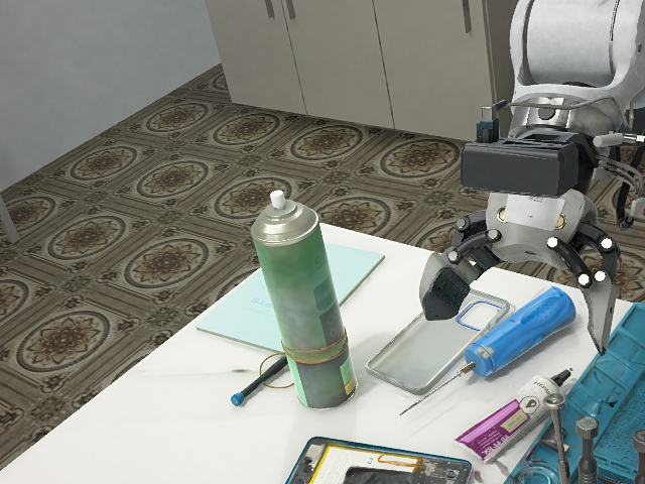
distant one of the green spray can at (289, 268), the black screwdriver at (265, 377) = the black screwdriver
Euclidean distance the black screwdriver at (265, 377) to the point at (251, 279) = 200 mm
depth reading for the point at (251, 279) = 1128 mm
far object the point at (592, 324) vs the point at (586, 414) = the point at (586, 414)
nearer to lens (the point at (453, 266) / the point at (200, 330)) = the point at (453, 266)
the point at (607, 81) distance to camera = 662 mm
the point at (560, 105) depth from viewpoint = 610 mm
